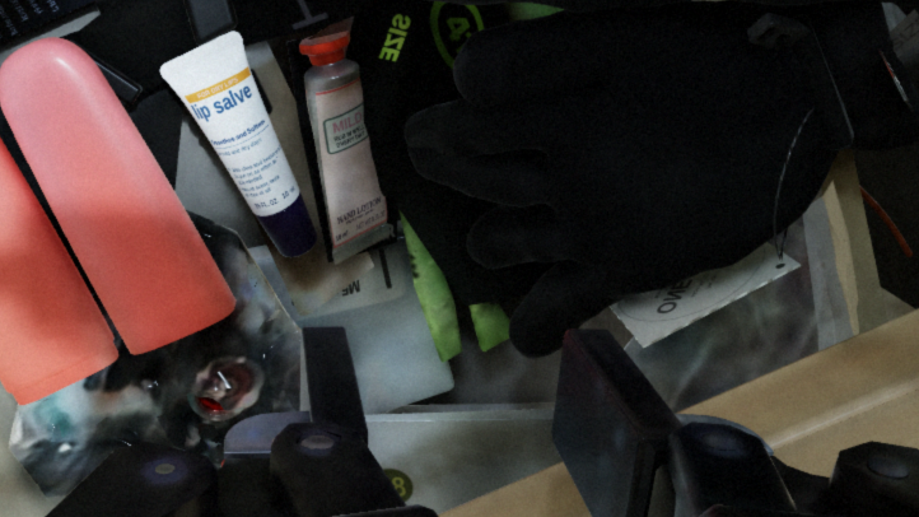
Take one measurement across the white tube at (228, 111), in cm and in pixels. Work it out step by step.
True size ≈ 6.2 cm
Endpoints: (197, 47), (278, 211)
Size in the image = √((278 − 197)² + (211 − 47)²) = 183 px
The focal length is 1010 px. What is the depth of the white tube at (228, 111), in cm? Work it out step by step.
Depth = focal length × true size / size in the image = 1010 × 6.2 / 183 = 34.2 cm
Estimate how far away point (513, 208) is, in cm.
35.3
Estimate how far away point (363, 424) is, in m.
0.133
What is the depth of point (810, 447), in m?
0.213
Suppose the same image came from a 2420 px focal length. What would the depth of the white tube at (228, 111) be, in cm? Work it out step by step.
Depth = focal length × true size / size in the image = 2420 × 6.2 / 183 = 82.0 cm
